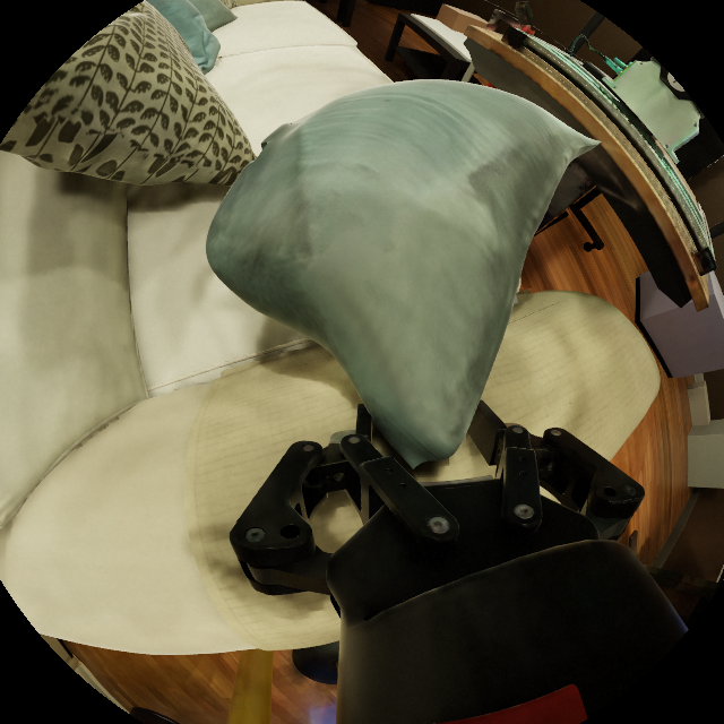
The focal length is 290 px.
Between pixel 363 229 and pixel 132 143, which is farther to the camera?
pixel 132 143

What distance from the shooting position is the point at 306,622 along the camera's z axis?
0.12 meters

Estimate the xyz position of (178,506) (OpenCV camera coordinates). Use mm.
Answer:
(-112, 88, 137)

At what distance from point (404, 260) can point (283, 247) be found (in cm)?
7.0

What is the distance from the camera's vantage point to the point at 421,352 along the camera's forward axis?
11.8 centimetres

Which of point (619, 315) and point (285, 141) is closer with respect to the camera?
point (285, 141)

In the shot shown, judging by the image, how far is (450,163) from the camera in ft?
0.42

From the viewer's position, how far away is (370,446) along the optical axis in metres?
0.11

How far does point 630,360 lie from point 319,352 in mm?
350

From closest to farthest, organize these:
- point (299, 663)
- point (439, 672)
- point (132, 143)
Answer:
1. point (439, 672)
2. point (132, 143)
3. point (299, 663)

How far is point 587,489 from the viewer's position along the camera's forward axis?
3.49 inches

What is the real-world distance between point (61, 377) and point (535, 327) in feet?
1.45

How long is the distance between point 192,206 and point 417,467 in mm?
453

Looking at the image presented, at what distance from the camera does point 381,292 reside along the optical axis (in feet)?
0.40

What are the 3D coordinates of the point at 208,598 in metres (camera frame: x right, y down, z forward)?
(-0.088, 0.136, 0.111)

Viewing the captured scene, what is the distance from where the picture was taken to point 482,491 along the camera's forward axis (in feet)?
0.28

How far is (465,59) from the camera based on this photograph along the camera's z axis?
74.6 centimetres
